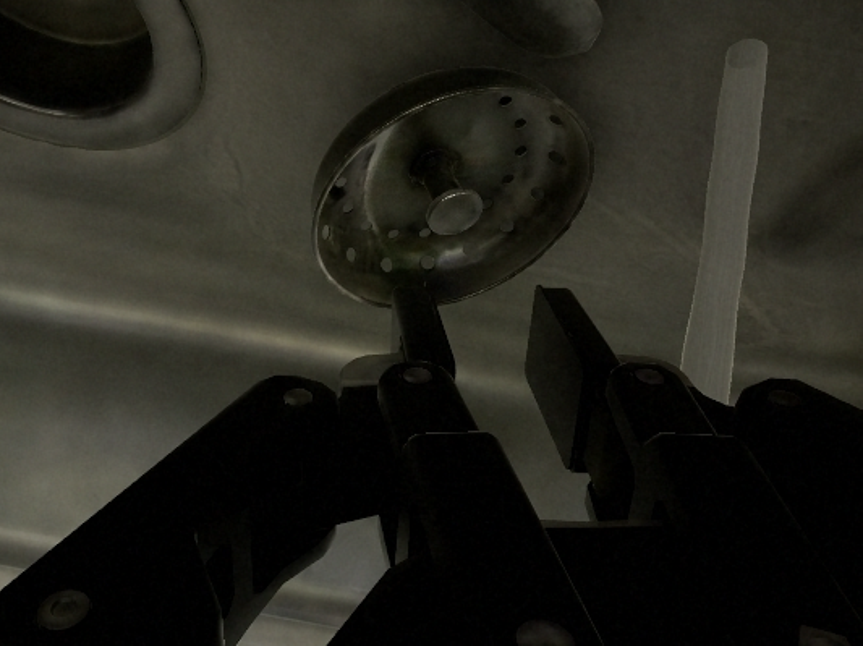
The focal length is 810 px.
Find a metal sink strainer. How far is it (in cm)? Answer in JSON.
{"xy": [403, 141], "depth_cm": 21.8}
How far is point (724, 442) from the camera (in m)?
0.10
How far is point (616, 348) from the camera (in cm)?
32.6
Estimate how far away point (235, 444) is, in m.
0.11
